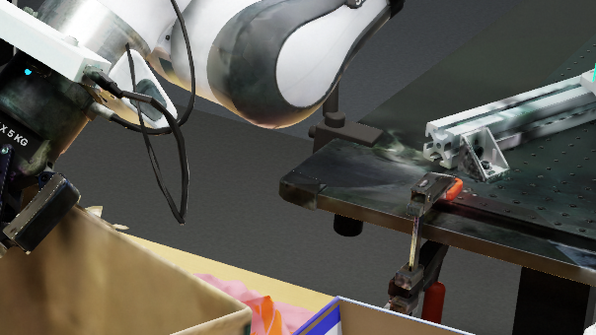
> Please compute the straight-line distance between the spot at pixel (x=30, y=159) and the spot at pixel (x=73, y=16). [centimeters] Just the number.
11
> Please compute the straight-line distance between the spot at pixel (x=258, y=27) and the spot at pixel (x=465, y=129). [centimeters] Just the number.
60
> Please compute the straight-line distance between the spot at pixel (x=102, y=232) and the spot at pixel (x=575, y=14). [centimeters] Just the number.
125
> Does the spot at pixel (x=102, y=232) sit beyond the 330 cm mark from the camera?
No
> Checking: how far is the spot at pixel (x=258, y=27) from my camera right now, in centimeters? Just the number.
140
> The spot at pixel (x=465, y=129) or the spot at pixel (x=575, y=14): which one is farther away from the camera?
spot at pixel (x=575, y=14)
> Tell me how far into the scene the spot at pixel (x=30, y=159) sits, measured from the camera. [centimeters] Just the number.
140
